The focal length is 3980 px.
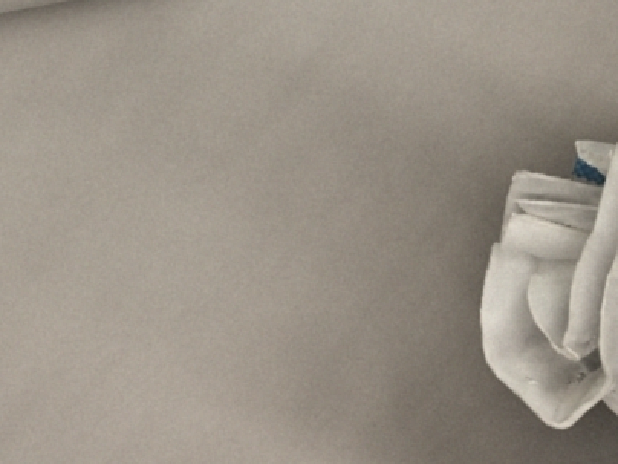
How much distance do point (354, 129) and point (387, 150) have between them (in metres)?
0.01

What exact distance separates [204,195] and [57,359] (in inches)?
2.48

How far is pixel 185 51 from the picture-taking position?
3.663 feet

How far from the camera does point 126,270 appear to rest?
1078 mm

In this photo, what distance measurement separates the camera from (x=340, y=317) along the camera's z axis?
41.75 inches

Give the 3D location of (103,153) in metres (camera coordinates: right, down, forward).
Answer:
(-0.057, -0.022, 1.100)

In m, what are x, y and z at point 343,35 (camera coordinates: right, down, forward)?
(0.010, -0.055, 1.113)

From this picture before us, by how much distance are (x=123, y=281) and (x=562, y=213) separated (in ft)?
0.47

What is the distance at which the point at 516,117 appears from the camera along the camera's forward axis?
1090 mm

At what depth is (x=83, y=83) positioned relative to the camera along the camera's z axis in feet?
3.66

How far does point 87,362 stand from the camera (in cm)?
106.3

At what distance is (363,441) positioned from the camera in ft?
3.41

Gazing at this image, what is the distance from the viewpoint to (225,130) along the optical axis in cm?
109.9

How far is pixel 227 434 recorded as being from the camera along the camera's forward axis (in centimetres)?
104.5

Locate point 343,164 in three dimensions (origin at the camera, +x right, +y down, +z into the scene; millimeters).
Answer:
(9, -18, 1088)
